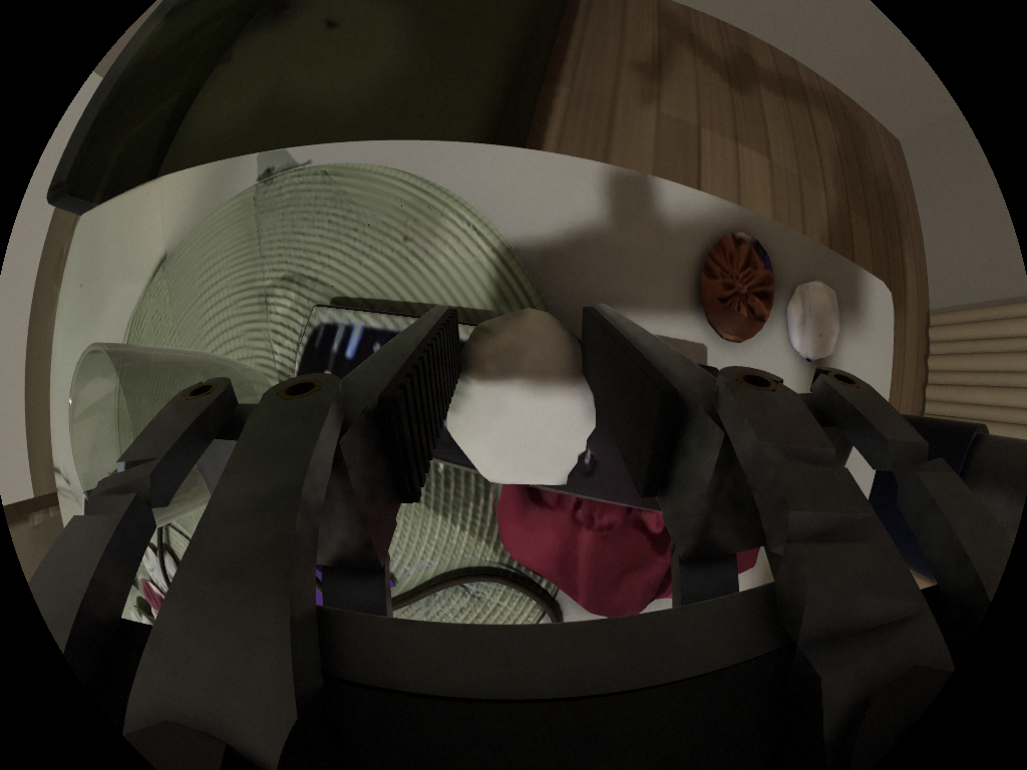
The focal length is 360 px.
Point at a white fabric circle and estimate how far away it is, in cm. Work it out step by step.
Position in the image: (517, 373)
Edge pixels: (519, 484), (523, 308)
Apparent size = √((523 − 519)² + (484 − 308)²) = 176 px
True size ≈ 5.5 cm
Distance = focal length × true size ÷ apparent size = 360 × 5.5 ÷ 176 = 11.2 cm
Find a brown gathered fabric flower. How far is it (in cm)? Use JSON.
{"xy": [726, 301], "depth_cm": 17.4}
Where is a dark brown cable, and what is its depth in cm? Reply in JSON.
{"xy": [526, 588], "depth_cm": 18.0}
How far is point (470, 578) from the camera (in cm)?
17.9
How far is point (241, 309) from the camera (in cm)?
18.4
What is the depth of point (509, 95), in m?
0.465
